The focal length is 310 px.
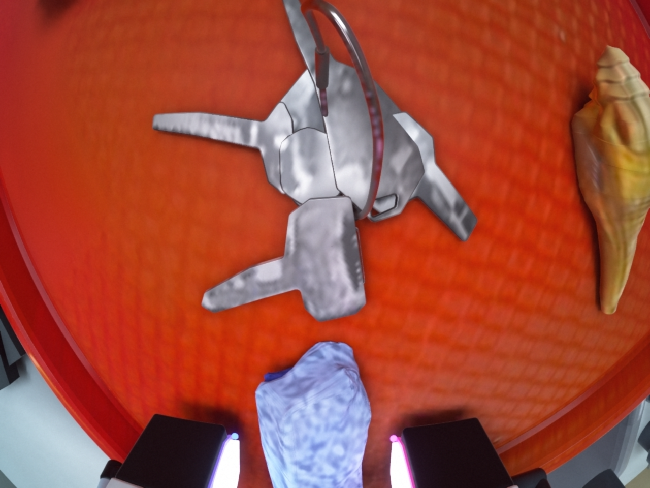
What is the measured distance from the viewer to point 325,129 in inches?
2.72

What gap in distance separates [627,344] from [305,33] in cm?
16.9

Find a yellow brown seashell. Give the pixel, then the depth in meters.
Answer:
(624, 165), 0.049 meters

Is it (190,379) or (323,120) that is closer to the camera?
(323,120)

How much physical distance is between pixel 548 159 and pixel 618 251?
1.45 inches

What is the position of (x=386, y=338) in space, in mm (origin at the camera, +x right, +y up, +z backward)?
(18, -27, -86)

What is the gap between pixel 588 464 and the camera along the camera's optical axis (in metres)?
0.152

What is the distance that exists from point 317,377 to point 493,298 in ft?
0.182

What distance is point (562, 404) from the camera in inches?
3.54

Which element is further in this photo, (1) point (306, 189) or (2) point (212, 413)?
(2) point (212, 413)

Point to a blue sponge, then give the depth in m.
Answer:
(300, 406), 0.066 m

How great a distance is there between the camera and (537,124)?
6.9 centimetres

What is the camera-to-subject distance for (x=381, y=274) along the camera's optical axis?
81mm

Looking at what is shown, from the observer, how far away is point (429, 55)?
6.8 cm

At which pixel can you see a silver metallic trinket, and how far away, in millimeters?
[360, 145], 69 millimeters

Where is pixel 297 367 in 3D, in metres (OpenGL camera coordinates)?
(-0.007, -0.033, -0.079)

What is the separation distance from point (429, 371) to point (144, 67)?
129mm

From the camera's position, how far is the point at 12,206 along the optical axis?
85 mm

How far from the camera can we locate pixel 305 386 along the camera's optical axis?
0.232 ft
